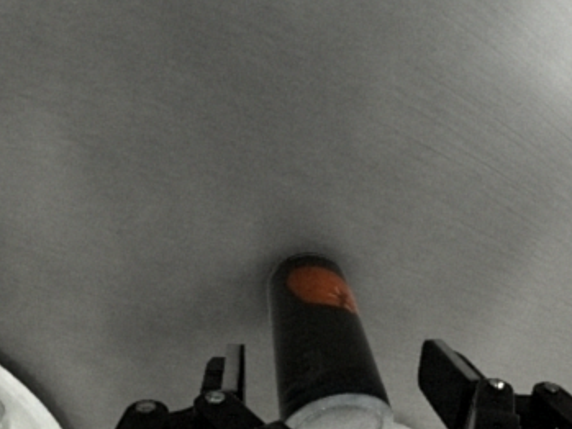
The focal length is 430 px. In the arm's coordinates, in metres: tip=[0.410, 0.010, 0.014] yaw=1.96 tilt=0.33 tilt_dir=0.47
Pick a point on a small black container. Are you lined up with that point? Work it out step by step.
Small black container: at (302, 295)
Going straight down, the gripper lands at: (312, 276)
Offset right in the picture ≈ -0.010 m
Offset up in the picture ≈ 0.014 m, ignoring height (the point only appears below the landing spot because of the viewpoint)
Picture right, in the arm's axes = (cos(yaw), sin(yaw)) = (cos(1.96), sin(1.96)) = (-0.379, 0.925)
Picture up, in the arm's axes = (-sin(yaw), cos(yaw)) = (-0.925, -0.379)
Move = offset right * picture right + offset up * picture up = -0.010 * (-0.379, 0.925) + 0.014 * (-0.925, -0.379) = (-0.009, -0.015) m
Target = tip + move = (0.410, 0.010) + (-0.009, -0.015) = (0.401, -0.005) m
Length of the move = sqrt((-0.009)^2 + (-0.015)^2) = 0.017 m
Lined up (within 0.02 m)? 0.017 < 0.02, so yes
